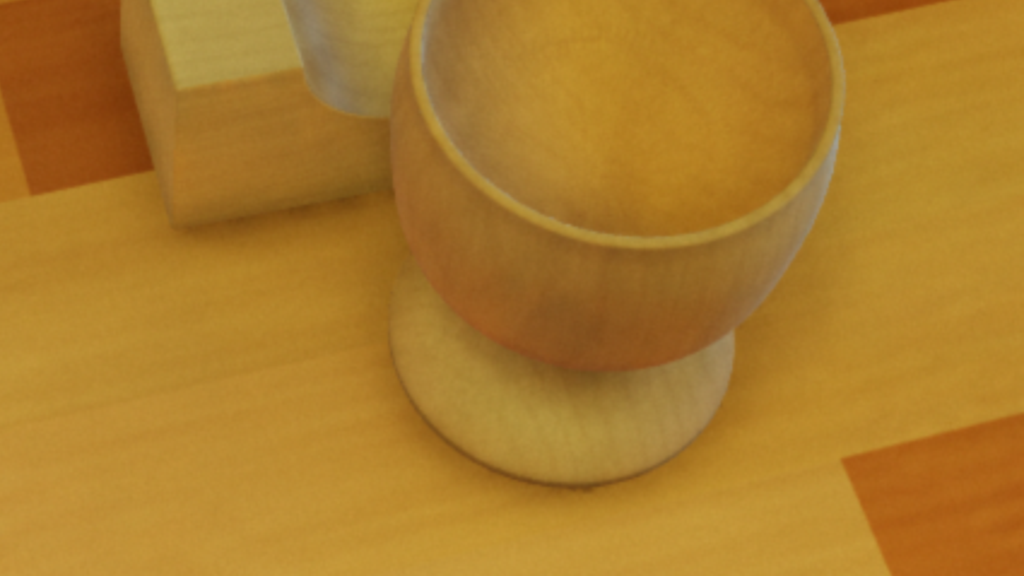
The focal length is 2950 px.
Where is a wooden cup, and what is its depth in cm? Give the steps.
Location: (593, 121)
Opposite edges: (390, 121), (794, 256)
Span in the image = √((794 - 390)² + (256 - 121)²) = 426 px
Actual span ≈ 4.4 cm
Distance = focal length · actual span / span in the image = 2950 · 4.4 / 426 = 30.5 cm
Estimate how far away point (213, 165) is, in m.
0.349
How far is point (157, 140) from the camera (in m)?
0.356
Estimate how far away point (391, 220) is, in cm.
36.3
